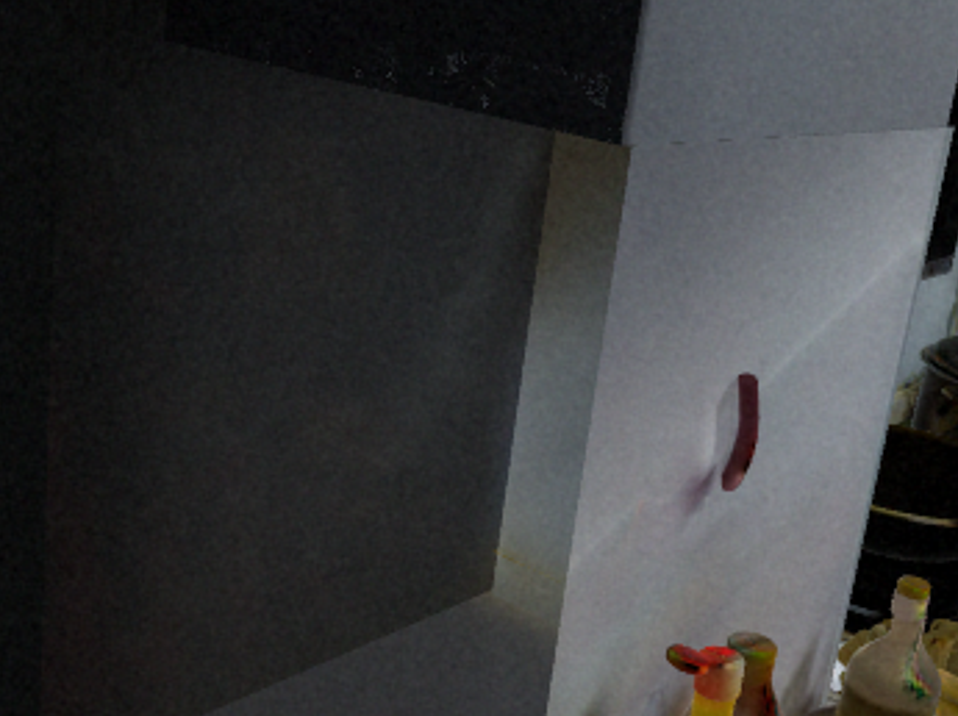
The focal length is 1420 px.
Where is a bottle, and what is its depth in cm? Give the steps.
Location: (892, 686)
Opposite edges: (844, 682), (938, 705)
Size in the image = sqrt((938 - 844)^2 + (705 - 682)^2) = 97 px
Actual size: about 8.5 cm
Depth = focal length * actual size / size in the image = 1420 * 8.5 / 97 = 124.4 cm
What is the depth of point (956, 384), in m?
1.988
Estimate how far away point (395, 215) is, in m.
1.344
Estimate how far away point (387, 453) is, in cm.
143.7
